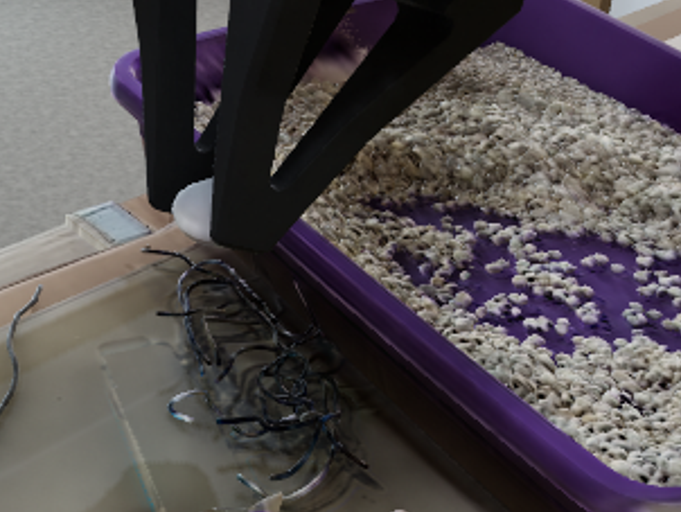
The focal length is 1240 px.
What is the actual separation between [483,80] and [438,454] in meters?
0.246

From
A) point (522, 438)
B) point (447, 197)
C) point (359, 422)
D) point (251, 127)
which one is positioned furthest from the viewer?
point (447, 197)

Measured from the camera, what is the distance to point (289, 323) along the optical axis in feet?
1.500

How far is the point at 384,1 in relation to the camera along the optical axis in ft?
1.951

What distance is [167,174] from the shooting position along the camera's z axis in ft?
0.857

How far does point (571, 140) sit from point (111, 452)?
25.1 cm

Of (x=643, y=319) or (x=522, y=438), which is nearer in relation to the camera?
(x=522, y=438)

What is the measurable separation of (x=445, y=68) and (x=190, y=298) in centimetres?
23.2

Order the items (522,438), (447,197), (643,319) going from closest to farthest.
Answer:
(522,438) < (643,319) < (447,197)

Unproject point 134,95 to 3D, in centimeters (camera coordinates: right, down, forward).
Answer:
(-8.4, -6.5, 49.8)

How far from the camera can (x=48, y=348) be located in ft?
1.431

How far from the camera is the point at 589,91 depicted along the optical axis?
1.982 feet

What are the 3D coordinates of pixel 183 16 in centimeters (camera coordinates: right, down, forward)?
(-3.2, -4.9, 25.1)

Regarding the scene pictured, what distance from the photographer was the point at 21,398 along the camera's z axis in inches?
16.31

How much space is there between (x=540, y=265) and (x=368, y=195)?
7.8cm

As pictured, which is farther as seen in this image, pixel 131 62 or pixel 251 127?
pixel 131 62

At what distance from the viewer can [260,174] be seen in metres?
0.243

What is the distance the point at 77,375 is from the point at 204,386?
0.142 feet

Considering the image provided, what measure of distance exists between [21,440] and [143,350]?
0.058 meters

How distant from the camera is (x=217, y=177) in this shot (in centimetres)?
24.2

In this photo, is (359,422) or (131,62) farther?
(131,62)

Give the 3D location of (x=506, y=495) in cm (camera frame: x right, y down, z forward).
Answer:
(5.0, 7.2, 38.3)

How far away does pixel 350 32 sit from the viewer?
589 mm
